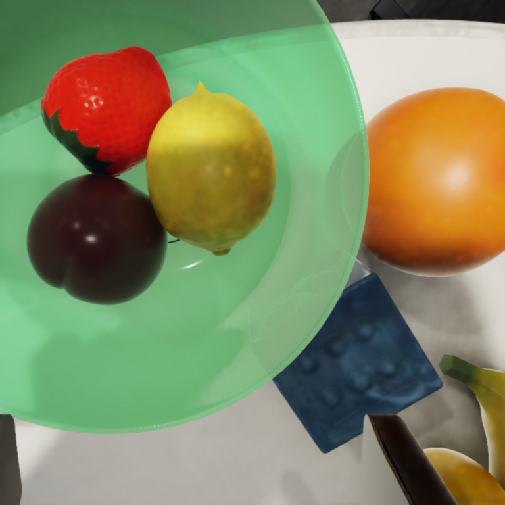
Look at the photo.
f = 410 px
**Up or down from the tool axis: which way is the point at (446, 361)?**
For pointing at the point at (446, 361), the required vertical shift in the gripper's own frame is down.

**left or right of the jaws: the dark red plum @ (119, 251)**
Easy: left.

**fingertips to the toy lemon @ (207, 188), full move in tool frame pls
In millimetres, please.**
It's 3 millimetres left, 53 millimetres up and 61 millimetres forward in the gripper's frame.

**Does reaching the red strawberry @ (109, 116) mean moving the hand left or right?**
Should be left.

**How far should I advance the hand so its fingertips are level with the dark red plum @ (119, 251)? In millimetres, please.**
I'd say 62 millimetres.

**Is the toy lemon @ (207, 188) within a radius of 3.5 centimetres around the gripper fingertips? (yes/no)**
No

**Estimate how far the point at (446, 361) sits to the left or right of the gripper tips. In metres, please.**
My estimate is 0.104 metres right.

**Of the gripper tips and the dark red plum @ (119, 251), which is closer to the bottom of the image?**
The gripper tips are closer to the bottom edge than the dark red plum @ (119, 251).

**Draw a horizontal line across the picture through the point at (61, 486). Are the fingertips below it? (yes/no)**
No.

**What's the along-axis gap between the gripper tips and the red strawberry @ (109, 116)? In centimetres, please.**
About 7.1 centimetres.

